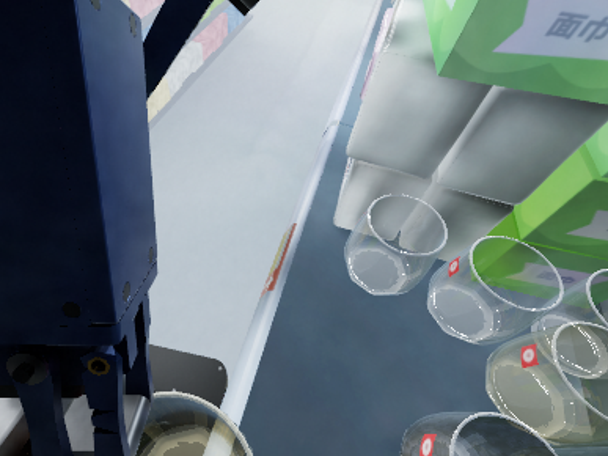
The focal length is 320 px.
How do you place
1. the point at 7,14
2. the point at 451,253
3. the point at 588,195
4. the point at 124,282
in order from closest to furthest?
the point at 7,14 < the point at 124,282 < the point at 588,195 < the point at 451,253

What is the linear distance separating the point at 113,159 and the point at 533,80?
0.895 feet

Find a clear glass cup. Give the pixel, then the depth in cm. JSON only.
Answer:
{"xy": [374, 258], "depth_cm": 32.8}

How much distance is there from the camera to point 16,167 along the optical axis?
55 mm

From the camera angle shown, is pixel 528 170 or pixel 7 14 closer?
pixel 7 14

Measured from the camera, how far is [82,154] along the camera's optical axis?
57 mm

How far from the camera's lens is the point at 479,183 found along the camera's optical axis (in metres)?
0.329

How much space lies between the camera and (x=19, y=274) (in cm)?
6.2

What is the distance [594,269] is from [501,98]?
0.692 feet

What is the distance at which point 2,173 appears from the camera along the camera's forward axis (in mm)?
55

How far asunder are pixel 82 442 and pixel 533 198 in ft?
1.294

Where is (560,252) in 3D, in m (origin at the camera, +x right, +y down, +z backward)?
(0.232, 0.023, -0.356)

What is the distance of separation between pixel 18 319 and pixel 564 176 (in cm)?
38.4

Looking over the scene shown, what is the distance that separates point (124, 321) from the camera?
3.02 inches

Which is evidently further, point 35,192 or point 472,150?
point 472,150

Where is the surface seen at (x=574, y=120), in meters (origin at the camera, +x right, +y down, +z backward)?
(0.186, -0.078, -0.271)

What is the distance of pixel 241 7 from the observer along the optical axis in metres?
0.407

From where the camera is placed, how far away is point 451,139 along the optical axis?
0.304 m
